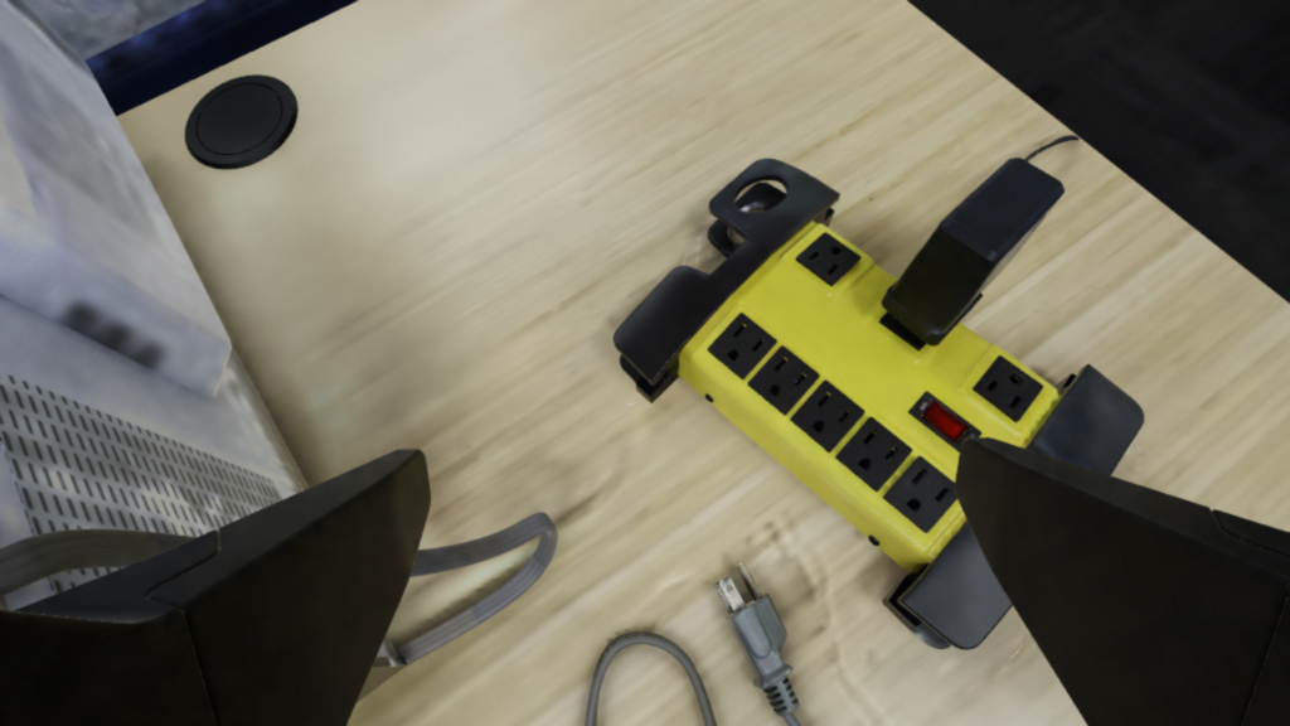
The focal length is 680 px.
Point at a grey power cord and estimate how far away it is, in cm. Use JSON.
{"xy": [425, 557], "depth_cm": 25.8}
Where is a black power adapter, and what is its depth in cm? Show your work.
Location: (953, 270)
Edges: (906, 327), (1036, 166)
Span in the image = √((1036 − 906)² + (327 − 166)²) = 207 px
Actual span ≈ 9.6 cm
Depth = focal length × actual span / span in the image = 680 × 9.6 / 207 = 31.5 cm
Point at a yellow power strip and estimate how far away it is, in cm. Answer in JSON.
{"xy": [810, 371], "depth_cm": 34.7}
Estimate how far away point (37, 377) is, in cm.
21.4
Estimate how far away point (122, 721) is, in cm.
5.3
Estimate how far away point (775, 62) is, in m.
0.489
